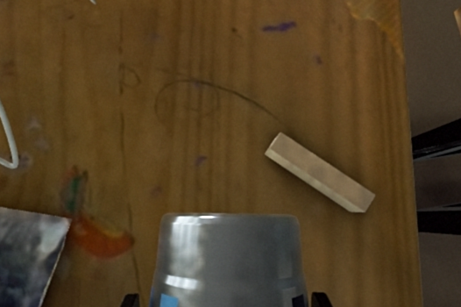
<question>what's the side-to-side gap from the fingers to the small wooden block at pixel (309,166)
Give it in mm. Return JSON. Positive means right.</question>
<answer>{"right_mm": 57}</answer>
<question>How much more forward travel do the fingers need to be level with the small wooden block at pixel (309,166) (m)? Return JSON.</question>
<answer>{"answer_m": 0.066}</answer>
